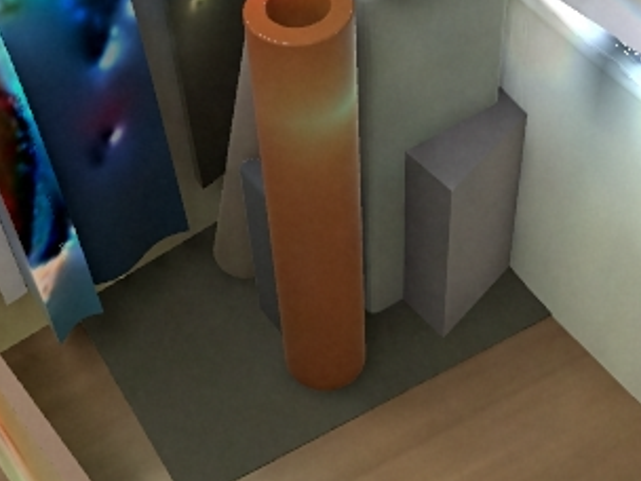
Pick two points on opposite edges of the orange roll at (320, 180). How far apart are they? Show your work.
Physical size: about 10.2 cm
Edges: (263, 185), (360, 177)
Size in the image = sqrt((360 - 263)^2 + (185 - 177)^2) = 97 px
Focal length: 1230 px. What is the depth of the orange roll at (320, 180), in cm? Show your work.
Distance = focal length * physical size / size in the image = 1230 * 10.2 / 97 = 129.3 cm
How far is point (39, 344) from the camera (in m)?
1.665
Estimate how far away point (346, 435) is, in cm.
153.3
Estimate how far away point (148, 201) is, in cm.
154.3
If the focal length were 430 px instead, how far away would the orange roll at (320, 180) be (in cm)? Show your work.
Distance = focal length * physical size / size in the image = 430 * 10.2 / 97 = 45.2 cm
